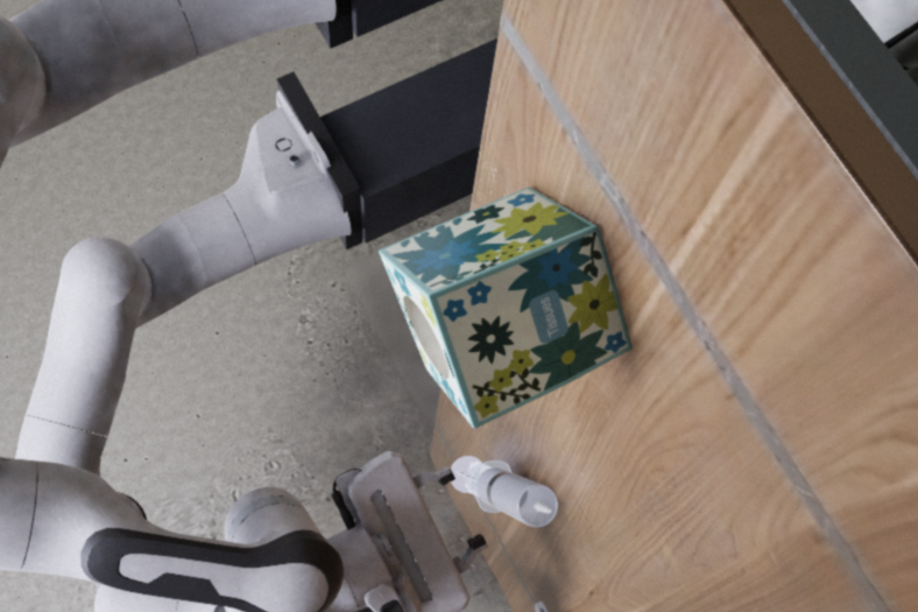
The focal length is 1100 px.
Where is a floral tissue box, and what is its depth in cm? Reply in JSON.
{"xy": [488, 346], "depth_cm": 75.3}
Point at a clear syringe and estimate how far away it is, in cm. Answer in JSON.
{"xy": [505, 493], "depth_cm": 124.5}
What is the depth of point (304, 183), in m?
1.468
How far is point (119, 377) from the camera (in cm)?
145.7
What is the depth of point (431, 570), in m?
1.256
